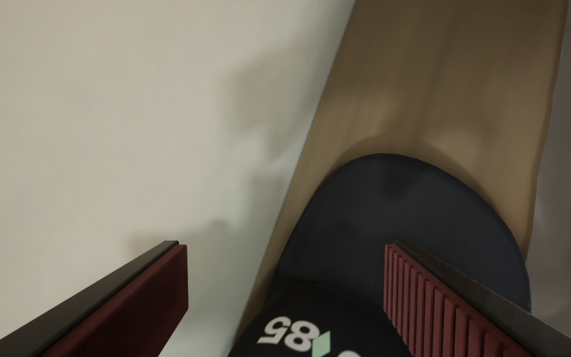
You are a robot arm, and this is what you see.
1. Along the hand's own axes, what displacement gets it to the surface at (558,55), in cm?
15.4 cm to the right, 9.5 cm up, 8.2 cm forward
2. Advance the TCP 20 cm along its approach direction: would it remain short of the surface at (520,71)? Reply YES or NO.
NO
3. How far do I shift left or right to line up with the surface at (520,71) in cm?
13.9 cm to the right
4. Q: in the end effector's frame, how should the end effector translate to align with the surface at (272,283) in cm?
1.0 cm to the left, 5.4 cm down
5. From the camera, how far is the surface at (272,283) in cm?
22.7 cm
